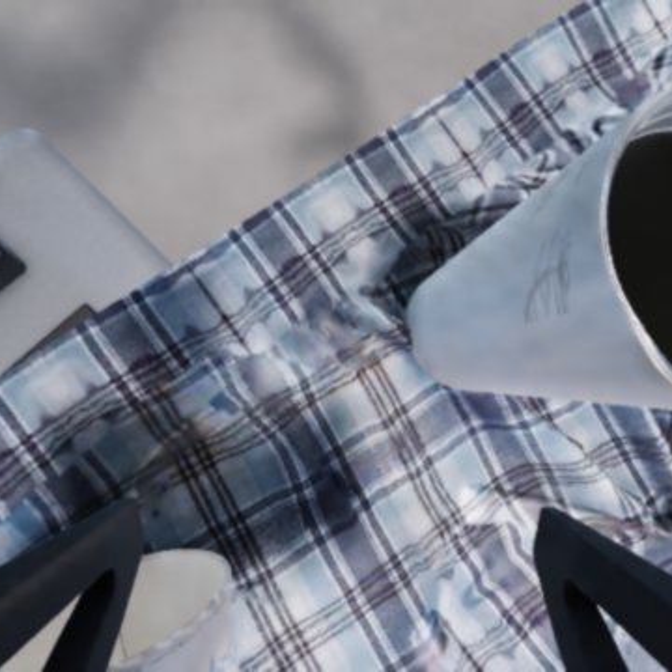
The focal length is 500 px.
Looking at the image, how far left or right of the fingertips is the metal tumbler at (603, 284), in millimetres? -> 61 millimetres right
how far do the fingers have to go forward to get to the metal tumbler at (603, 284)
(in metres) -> 0.025 metres
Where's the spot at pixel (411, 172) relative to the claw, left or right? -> right
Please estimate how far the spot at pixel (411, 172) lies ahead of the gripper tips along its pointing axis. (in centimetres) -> 21.6 centimetres
